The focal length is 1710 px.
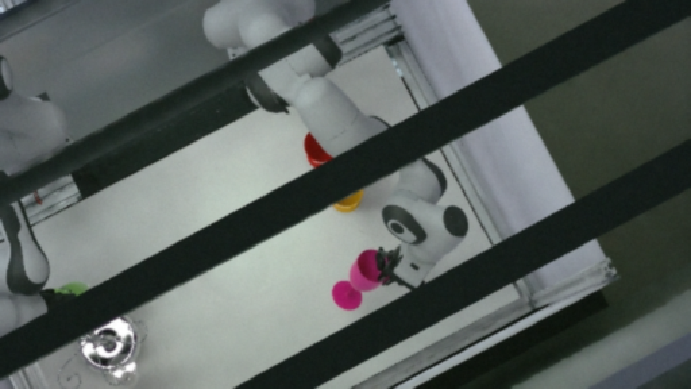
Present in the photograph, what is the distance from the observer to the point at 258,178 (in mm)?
4183

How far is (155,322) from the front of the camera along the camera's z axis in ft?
13.587

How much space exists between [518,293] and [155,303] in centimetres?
88.2

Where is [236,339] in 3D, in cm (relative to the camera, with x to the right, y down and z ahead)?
(-26.2, 35.0, 413.7)

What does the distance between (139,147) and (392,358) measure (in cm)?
80.1

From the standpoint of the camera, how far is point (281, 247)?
416.3 cm

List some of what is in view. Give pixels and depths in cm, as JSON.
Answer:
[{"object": "pink wine glass", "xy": [352, 296], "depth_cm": 400.6}]

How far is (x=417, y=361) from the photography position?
4.159 metres

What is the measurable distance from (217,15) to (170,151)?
0.496 meters

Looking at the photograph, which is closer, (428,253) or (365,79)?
(428,253)

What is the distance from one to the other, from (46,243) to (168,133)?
0.399m

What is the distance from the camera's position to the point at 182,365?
4129mm

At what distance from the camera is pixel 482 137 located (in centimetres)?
390.0

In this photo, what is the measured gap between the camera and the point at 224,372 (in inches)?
162.52

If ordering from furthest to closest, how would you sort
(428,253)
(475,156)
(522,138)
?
(475,156)
(428,253)
(522,138)

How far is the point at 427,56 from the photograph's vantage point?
13.421 feet

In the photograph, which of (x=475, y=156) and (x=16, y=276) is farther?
(x=475, y=156)

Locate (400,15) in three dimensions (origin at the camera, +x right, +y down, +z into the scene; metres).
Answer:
(0.133, -0.436, 4.182)
